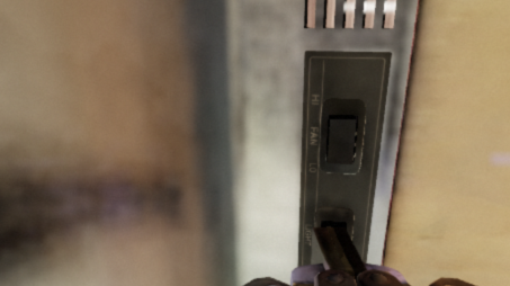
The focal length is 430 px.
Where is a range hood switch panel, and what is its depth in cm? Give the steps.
Position in the image: (373, 70)
Edge pixels: (301, 157), (379, 160)
Apparent span = √((379 − 301)² + (160 − 157)²) = 78 px
True span ≈ 3.0 cm
Distance = focal length × true span ÷ apparent span = 430 × 3.0 ÷ 78 = 16.5 cm
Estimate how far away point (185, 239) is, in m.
0.161
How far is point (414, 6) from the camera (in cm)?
14.3
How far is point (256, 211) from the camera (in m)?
0.190
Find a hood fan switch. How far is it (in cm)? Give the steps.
Position in the image: (345, 149)
Edge pixels: (339, 163), (343, 116)
Apparent span = √((343 − 339)² + (163 − 116)²) = 47 px
True span ≈ 1.8 cm
Distance = focal length × true span ÷ apparent span = 430 × 1.8 ÷ 47 = 16.5 cm
